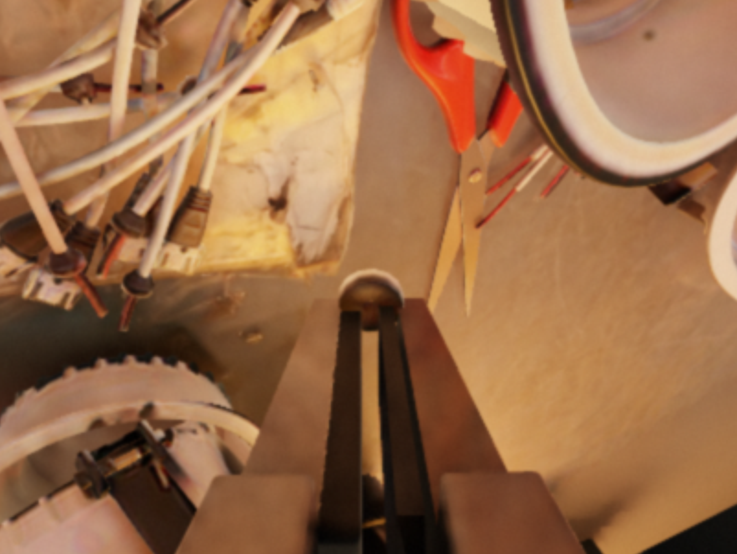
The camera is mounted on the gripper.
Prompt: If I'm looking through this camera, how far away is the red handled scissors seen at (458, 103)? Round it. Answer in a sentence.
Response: The distance from the camera to the red handled scissors seen at (458, 103) is 20 centimeters.

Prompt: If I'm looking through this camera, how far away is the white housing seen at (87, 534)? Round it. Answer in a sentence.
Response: The distance from the camera to the white housing seen at (87, 534) is 14 centimeters.

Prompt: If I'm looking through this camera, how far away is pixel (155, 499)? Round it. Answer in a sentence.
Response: The distance from the camera to pixel (155, 499) is 14 centimeters.

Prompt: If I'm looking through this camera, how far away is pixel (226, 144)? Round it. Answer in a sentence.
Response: The distance from the camera to pixel (226, 144) is 17 centimeters.

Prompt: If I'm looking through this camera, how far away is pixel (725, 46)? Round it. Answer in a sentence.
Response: The distance from the camera to pixel (725, 46) is 11 centimeters.

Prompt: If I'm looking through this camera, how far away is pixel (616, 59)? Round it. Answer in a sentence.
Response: The distance from the camera to pixel (616, 59) is 11 centimeters.

